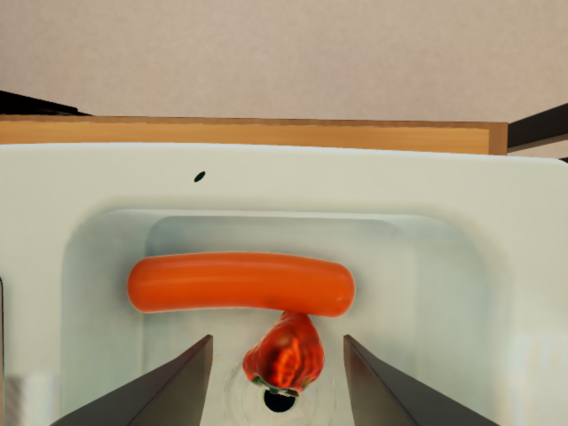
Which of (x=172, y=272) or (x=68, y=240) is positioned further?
(x=172, y=272)

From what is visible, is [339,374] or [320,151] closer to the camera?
[320,151]

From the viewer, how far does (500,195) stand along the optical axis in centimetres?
10.5

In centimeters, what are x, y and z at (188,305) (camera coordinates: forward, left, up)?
(13.9, 4.5, -4.3)

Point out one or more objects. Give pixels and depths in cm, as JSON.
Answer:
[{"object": "orange toy", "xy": [214, 281], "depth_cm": 13.6}]

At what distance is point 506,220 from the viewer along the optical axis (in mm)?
105

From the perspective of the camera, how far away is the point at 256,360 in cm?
13.4

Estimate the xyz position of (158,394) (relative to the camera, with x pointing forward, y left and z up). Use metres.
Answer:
(0.083, 0.035, -0.051)

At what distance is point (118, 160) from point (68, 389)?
0.087 m

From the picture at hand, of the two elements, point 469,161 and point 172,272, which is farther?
point 172,272

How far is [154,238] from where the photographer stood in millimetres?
163

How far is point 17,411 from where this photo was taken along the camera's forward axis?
0.350 feet

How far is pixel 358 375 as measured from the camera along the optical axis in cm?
11.0

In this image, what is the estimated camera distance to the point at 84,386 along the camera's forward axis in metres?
0.119

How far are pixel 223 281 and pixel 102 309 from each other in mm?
52

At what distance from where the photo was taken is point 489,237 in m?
0.106

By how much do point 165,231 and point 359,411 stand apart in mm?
124

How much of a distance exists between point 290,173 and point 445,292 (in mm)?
95
